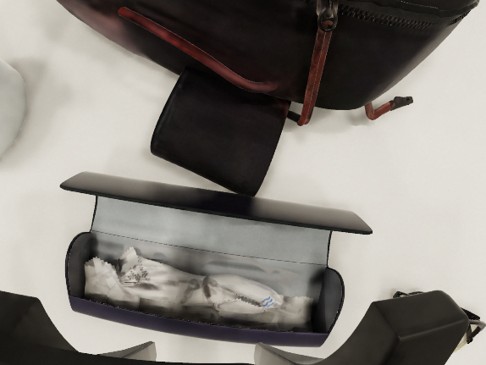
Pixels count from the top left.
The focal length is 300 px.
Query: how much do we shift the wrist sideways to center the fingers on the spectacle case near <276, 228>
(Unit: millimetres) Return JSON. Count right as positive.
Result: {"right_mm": 46}
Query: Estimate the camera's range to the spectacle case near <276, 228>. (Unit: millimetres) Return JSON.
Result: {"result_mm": 195}
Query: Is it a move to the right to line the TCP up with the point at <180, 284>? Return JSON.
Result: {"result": false}
